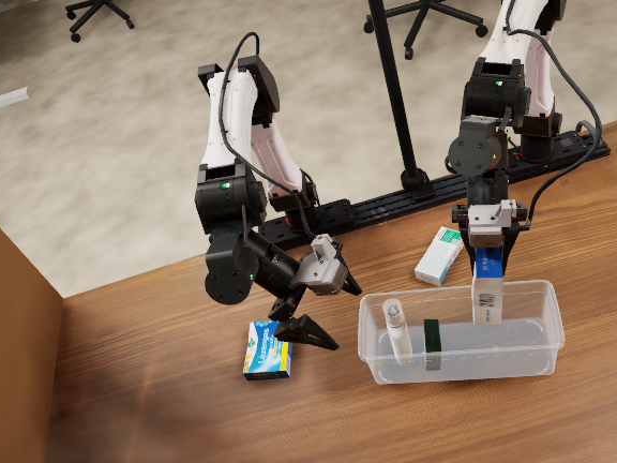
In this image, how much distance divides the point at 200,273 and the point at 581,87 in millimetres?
1954

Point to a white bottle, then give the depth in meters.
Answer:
(403, 341), 1.001 meters

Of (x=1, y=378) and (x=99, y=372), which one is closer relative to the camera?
(x=1, y=378)

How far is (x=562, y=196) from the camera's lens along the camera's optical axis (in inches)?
48.08

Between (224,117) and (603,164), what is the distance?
821 mm

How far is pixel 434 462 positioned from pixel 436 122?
1.90 metres

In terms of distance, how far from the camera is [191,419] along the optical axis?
3.596 feet

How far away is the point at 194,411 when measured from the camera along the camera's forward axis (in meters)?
1.11

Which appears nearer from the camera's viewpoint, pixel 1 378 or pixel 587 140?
pixel 1 378

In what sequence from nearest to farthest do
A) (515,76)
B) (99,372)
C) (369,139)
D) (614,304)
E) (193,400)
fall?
(515,76), (614,304), (193,400), (99,372), (369,139)

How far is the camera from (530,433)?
93.0 cm

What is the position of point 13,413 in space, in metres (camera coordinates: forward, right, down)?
(1.073, -0.499, 0.307)

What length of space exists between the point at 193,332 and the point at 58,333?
0.30 meters

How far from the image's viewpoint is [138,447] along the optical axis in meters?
1.09

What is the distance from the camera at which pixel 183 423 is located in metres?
1.09

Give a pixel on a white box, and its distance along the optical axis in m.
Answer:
[444,249], 1.172 m

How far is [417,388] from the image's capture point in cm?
102.6

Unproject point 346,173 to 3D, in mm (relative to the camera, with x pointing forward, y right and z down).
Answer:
(2545, 156, -240)

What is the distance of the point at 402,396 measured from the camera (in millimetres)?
1024
